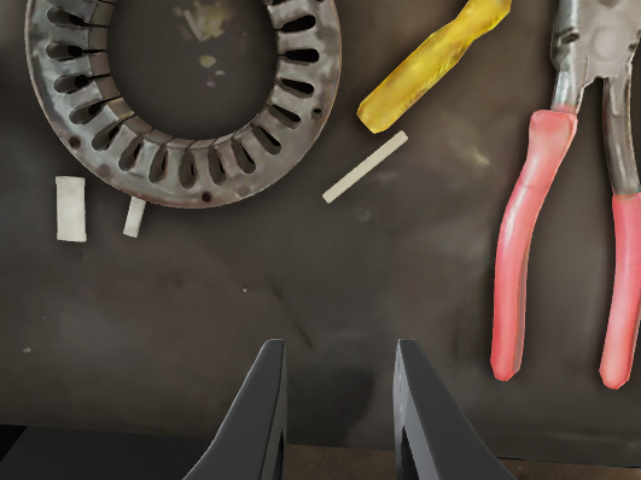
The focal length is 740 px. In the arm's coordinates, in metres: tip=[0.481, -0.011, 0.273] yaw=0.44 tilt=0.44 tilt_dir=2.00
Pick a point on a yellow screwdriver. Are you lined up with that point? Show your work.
Yellow screwdriver: at (448, 47)
Where the gripper would land: (327, 162)
Error right in the picture ≈ 0.051 m
Error up in the picture ≈ 0.052 m
Picture right, in the arm's axes = (cos(yaw), sin(yaw)) = (cos(0.44), sin(0.44)) = (0.905, 0.426)
Picture up, in the arm's axes = (-sin(yaw), cos(yaw)) = (-0.426, 0.905)
Move = error right * picture right + error up * picture up = 0.051 * (0.905, 0.426) + 0.052 * (-0.426, 0.905) = (0.024, 0.069) m
Goal = tip + move = (0.481, -0.011) + (0.024, 0.069) = (0.505, 0.058) m
Length of the move = sqrt(0.024^2 + 0.069^2) = 0.073 m
Lined up (within 0.02 m)? 0.073 >= 0.02, so no
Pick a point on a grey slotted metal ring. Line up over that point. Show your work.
Grey slotted metal ring: at (223, 188)
Where the gripper would land: (327, 162)
Error right in the picture ≈ -0.045 m
Error up in the picture ≈ -0.006 m
Picture right, in the arm's axes = (cos(yaw), sin(yaw)) = (cos(0.44), sin(0.44)) = (0.905, 0.426)
Picture up, in the arm's axes = (-sin(yaw), cos(yaw)) = (-0.426, 0.905)
Move = error right * picture right + error up * picture up = -0.045 * (0.905, 0.426) + (-0.006) * (-0.426, 0.905) = (-0.038, -0.025) m
Goal = tip + move = (0.481, -0.011) + (-0.038, -0.025) = (0.443, -0.036) m
Length of the move = sqrt((-0.038)^2 + (-0.025)^2) = 0.045 m
Lined up to begin with (within 0.02 m)? 0.045 >= 0.02, so no
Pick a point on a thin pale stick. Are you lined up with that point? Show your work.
Thin pale stick: at (401, 135)
Where the gripper would land: (327, 162)
Error right in the picture ≈ 0.034 m
Error up in the picture ≈ 0.013 m
Picture right, in the arm's axes = (cos(yaw), sin(yaw)) = (cos(0.44), sin(0.44)) = (0.905, 0.426)
Picture up, in the arm's axes = (-sin(yaw), cos(yaw)) = (-0.426, 0.905)
Move = error right * picture right + error up * picture up = 0.034 * (0.905, 0.426) + 0.013 * (-0.426, 0.905) = (0.025, 0.026) m
Goal = tip + move = (0.481, -0.011) + (0.025, 0.026) = (0.506, 0.015) m
Length of the move = sqrt(0.025^2 + 0.026^2) = 0.036 m
Lined up (within 0.02 m)? 0.036 >= 0.02, so no
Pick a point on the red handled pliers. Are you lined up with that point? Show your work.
Red handled pliers: at (582, 41)
Where the gripper would land: (327, 162)
Error right in the picture ≈ 0.111 m
Error up in the picture ≈ 0.054 m
Picture right, in the arm's axes = (cos(yaw), sin(yaw)) = (cos(0.44), sin(0.44)) = (0.905, 0.426)
Picture up, in the arm's axes = (-sin(yaw), cos(yaw)) = (-0.426, 0.905)
Move = error right * picture right + error up * picture up = 0.111 * (0.905, 0.426) + 0.054 * (-0.426, 0.905) = (0.077, 0.096) m
Goal = tip + move = (0.481, -0.011) + (0.077, 0.096) = (0.558, 0.085) m
Length of the move = sqrt(0.077^2 + 0.096^2) = 0.123 m
Lined up (within 0.02 m)? 0.123 >= 0.02, so no
